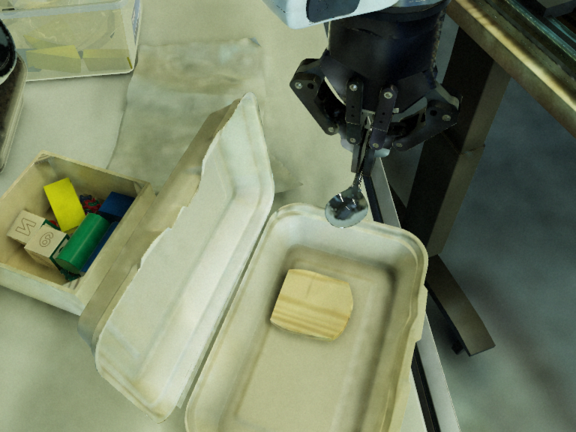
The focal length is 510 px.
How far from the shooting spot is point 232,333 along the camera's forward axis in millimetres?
440

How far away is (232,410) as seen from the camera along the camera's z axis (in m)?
0.434

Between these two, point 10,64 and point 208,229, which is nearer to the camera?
point 208,229

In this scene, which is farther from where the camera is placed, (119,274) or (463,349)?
(463,349)

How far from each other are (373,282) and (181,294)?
0.190 meters

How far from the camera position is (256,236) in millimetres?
467

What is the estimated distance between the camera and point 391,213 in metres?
0.609

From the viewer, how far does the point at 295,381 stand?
0.444 metres

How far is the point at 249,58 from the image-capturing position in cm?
69.4

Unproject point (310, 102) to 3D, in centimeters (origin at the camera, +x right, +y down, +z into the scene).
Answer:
(1.7, -8.8, 39.5)

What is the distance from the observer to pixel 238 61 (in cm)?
69.2

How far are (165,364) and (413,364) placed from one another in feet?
0.816

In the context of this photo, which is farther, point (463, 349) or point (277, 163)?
point (463, 349)

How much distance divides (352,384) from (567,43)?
543 millimetres

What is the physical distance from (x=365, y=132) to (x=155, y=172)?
267 millimetres

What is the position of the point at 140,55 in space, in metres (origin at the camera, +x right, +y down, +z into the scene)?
(-0.201, -0.220, 0.693)

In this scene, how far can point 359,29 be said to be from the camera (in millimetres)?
306
